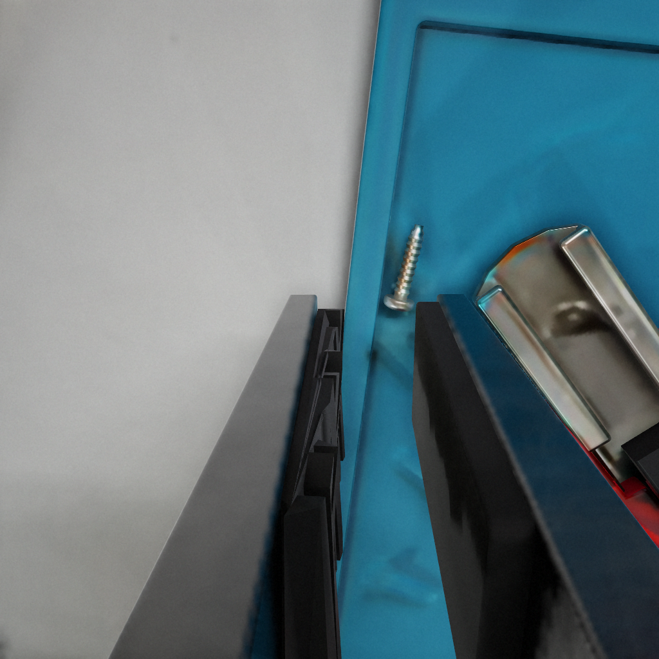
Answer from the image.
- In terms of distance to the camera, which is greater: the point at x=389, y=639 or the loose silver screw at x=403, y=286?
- The point at x=389, y=639.
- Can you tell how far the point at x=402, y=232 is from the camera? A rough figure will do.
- 10 centimeters.
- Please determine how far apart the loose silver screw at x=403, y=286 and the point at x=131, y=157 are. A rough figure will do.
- 5 centimeters.
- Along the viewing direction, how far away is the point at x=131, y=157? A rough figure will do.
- 10 centimeters.
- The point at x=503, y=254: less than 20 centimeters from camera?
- Yes.
